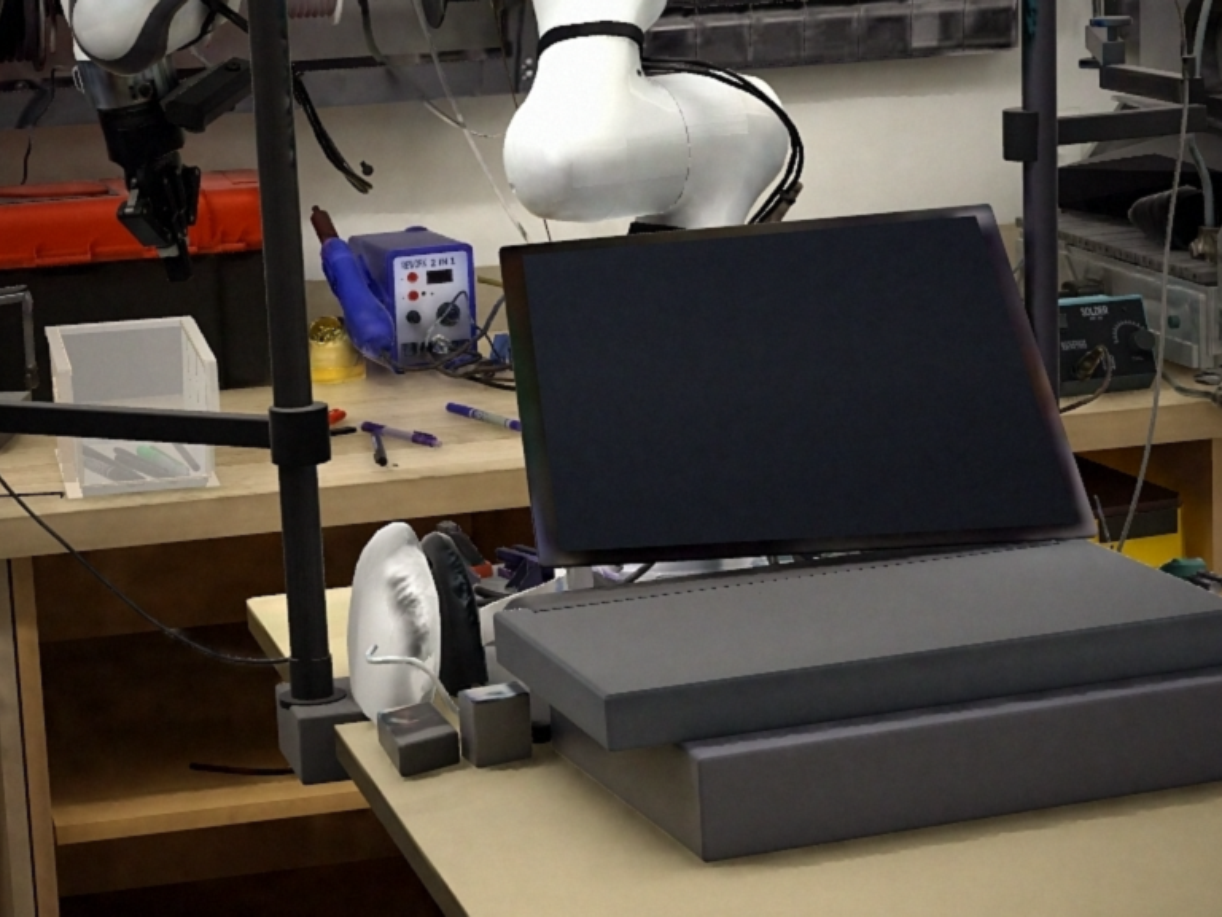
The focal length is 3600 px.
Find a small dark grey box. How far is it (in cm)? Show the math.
Position in the image: (508, 723)
Edge pixels: (382, 745), (531, 718)
Span in the image = √((531 - 382)² + (745 - 718)²) = 151 px
Real span ≈ 11.0 cm
Distance = focal length · real span / span in the image = 3600 · 11.0 / 151 = 262.3 cm
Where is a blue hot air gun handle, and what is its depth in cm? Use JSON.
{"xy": [360, 328], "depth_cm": 377.6}
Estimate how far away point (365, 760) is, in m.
2.495
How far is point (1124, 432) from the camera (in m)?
3.532
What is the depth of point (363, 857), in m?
4.209
